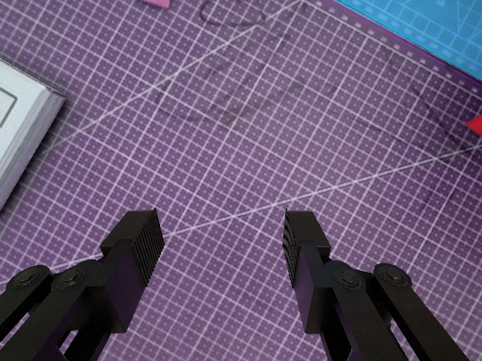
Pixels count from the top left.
Question: Need the vertical delta between the gripper's pointing axis and point (18, 133) in end-effector coordinates. Use a full sentence.
Answer: In the end effector frame, the vertical misalignment between the approach axis and point (18, 133) is 15 mm up.

Question: How do I get my jaws over to point (454, 148)? Need all three directions. Use a full sentence.
Answer: The fingertips will meet point (454, 148) after a gripper-frame move of 149 mm right, 1 mm up and 78 mm forward.

Question: How far must I push the gripper forward so the fingertips line up with point (18, 133)? Use a full sentence.
Answer: The forward offset of point (18, 133) from the gripper's fingertips along the gripper's axis is 67 mm.

Question: If you want to line up with point (209, 217), is it a left or a right move? Use a full sentence.
Answer: For alignment with point (209, 217), the direction of travel is left.

Question: What's the left-right separation from the fingertips to point (18, 133)? Use a full sentence.
Answer: With respect to the gripper tips, the lateral displacement of point (18, 133) is 126 mm left.

Question: Could you estimate how far point (209, 217) is from the camera? Use a full sentence.
Answer: From where the picture was taken, point (209, 217) is about 146 mm away.

